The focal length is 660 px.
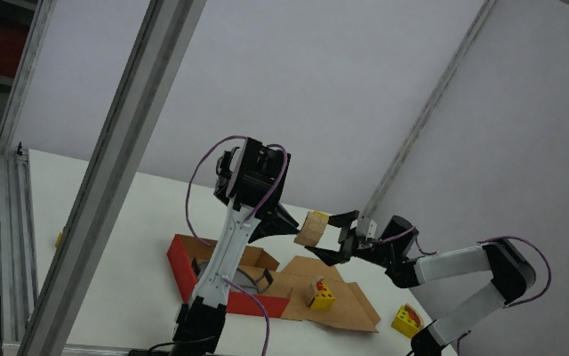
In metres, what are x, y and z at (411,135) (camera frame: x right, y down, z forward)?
(0.424, -0.141, 2.200)

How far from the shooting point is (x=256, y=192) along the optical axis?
1.205 meters

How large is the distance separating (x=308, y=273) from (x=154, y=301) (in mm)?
522

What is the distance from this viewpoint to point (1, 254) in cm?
138.5

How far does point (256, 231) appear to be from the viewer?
1.507 meters

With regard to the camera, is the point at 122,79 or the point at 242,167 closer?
the point at 122,79

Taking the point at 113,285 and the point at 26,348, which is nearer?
the point at 26,348

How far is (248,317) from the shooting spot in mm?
1519

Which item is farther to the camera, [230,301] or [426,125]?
[426,125]

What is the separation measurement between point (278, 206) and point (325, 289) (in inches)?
11.71

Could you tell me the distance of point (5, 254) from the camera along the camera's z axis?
1.390m

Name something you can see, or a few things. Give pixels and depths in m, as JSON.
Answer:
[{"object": "slice", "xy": [303, 238], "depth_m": 1.559}, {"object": "toy", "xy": [323, 301], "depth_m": 1.666}]

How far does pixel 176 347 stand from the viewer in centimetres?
122.6

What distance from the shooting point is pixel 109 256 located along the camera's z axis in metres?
1.484

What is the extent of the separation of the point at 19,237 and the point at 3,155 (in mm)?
352

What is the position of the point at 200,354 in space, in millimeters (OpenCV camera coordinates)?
(-157, 329, 1226)

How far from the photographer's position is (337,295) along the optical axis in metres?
1.779

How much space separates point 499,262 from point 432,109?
87.3 cm
